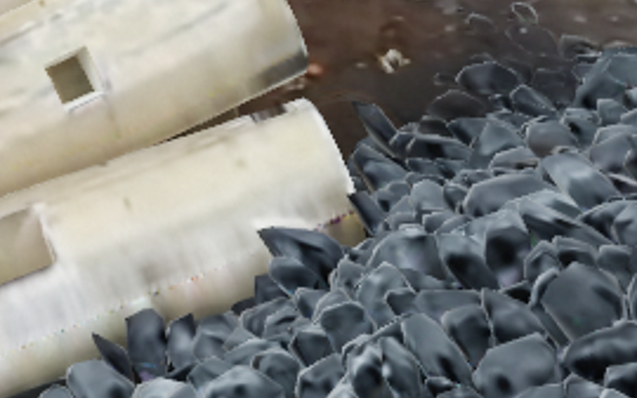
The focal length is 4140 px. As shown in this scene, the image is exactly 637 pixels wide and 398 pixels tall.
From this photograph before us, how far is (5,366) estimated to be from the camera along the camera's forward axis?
1604 millimetres

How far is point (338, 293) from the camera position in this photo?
1554 mm

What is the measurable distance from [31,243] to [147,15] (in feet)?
0.336

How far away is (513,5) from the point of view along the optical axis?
6.006 ft

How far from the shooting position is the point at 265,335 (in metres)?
1.572

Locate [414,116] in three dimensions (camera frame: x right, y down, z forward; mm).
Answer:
(41, -35, 1783)

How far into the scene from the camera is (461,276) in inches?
58.42

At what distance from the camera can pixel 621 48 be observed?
177.3 cm

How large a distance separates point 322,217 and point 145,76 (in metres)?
0.089

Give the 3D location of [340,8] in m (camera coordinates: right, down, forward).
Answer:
(0.010, -0.085, 1.840)

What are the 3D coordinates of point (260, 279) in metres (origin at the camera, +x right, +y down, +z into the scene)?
(-0.022, 0.031, 1.606)

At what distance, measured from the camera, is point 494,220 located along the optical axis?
1.491 metres

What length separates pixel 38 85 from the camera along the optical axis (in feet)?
5.299

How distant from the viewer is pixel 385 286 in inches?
58.38

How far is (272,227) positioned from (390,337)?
0.169 m
